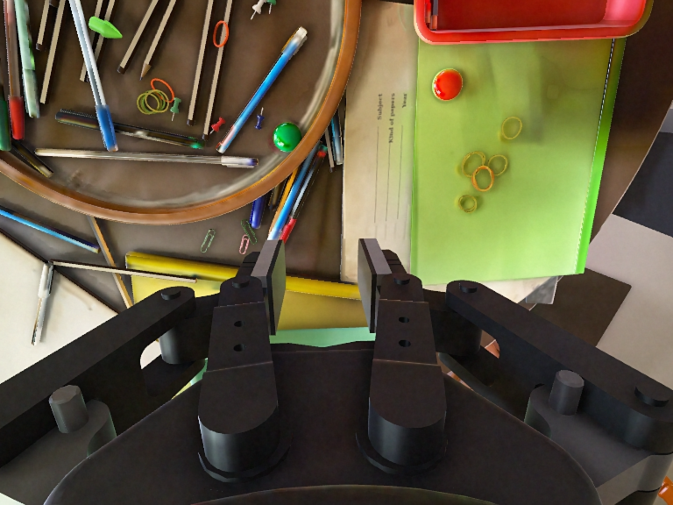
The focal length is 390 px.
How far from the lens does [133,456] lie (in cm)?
6.1

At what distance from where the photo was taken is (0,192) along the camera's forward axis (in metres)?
0.443

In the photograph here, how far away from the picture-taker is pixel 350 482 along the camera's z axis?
0.057m

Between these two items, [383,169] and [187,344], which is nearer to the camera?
[187,344]

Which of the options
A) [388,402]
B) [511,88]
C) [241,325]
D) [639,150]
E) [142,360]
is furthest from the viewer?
[142,360]

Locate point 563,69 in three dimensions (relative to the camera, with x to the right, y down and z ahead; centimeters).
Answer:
(23.3, -18.8, 39.9)

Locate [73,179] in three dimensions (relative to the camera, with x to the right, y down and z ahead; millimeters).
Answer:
(-286, -80, 421)

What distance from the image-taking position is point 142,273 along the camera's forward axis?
0.463 m

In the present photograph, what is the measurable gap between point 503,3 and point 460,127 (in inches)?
4.67

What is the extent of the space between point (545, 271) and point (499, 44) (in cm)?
26.8

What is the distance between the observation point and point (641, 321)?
1.372 meters

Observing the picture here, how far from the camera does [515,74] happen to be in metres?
0.400

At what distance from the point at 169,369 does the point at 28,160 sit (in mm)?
423

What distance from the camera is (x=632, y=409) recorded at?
6.9cm

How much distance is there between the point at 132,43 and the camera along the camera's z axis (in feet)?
1.211

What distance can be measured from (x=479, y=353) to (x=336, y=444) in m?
0.067

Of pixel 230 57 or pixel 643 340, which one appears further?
pixel 643 340
